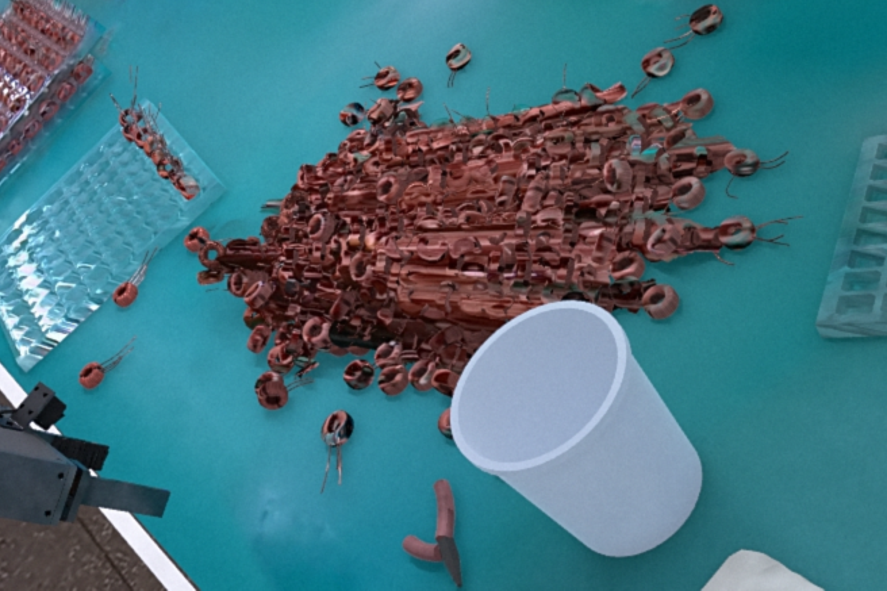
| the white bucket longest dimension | 6.9 inches |
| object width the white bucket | 4.3 inches |
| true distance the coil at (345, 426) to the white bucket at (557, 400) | 9.9 inches |
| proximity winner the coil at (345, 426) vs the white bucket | the white bucket |
